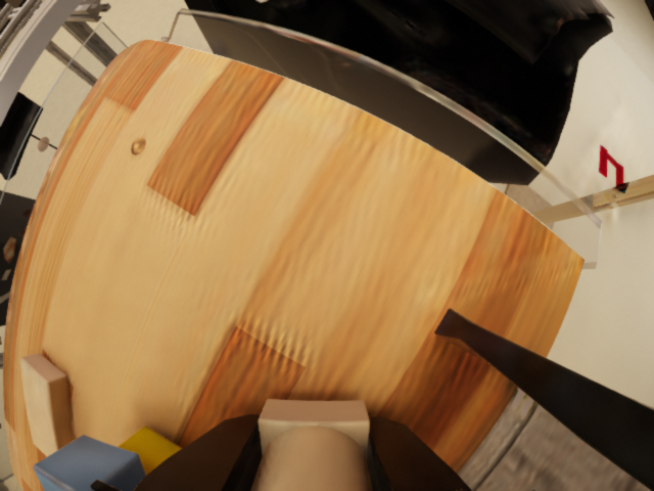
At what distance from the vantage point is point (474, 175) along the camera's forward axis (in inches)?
3.78

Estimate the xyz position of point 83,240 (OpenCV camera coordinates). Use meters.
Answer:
(-0.110, -0.002, 0.098)

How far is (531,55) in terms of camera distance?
118 mm

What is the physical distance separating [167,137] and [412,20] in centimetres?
19.9

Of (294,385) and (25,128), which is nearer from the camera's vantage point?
(294,385)

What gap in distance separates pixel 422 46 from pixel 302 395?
9.97 inches

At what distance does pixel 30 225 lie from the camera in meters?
0.100

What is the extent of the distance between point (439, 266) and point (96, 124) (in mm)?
168

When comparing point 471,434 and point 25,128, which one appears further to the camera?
point 25,128

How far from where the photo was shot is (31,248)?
0.099 meters

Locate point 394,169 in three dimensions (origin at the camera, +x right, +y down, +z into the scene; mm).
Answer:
(24, -27, 97)

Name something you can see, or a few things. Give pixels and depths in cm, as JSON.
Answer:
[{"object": "plain wooden block", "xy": [38, 395], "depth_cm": 7.7}]

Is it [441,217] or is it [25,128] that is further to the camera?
[25,128]

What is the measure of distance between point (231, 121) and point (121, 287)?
8.0cm

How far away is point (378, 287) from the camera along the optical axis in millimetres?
94

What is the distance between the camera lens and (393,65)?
0.238 m

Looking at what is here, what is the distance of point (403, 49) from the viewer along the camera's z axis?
0.211 meters

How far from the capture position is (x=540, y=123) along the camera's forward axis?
0.709ft
